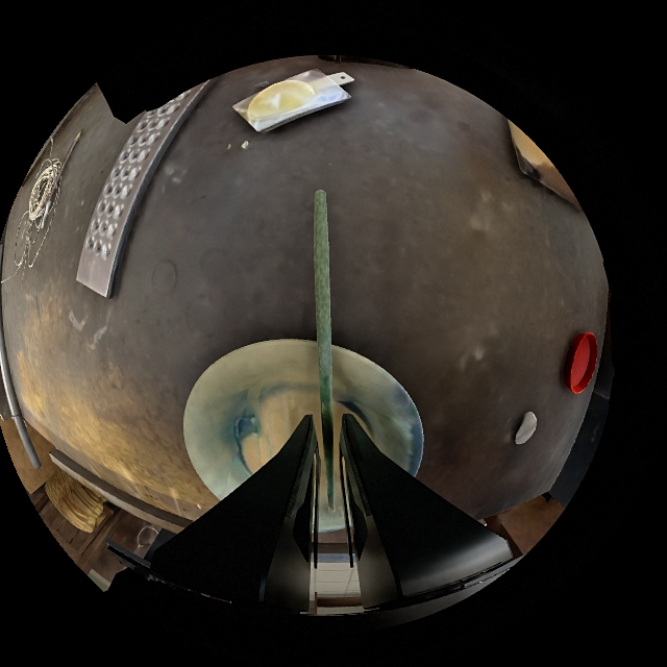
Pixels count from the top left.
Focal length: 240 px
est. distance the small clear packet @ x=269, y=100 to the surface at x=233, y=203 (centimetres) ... 6.5
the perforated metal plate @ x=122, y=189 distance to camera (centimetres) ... 8.9
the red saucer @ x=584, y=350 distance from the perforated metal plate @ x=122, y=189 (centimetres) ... 36.5
